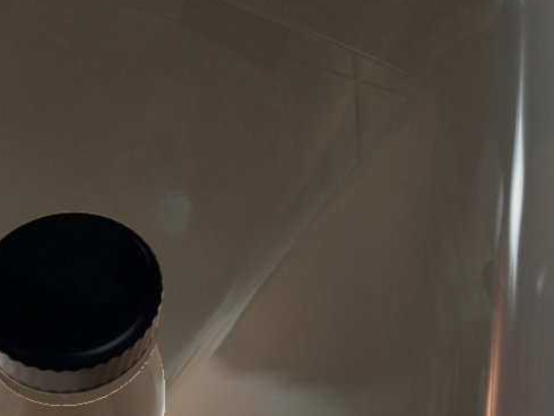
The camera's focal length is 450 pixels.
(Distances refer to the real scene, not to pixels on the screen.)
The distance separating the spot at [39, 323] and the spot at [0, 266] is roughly 0.012 m.
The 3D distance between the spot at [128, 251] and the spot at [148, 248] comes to 0.004 m.
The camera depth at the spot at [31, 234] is 0.075 m.
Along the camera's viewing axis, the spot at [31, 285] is 0.070 m out.
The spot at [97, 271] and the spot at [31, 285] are 0.010 m apart.
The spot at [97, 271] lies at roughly 0.075 m from the camera.
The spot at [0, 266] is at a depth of 0.070 m.
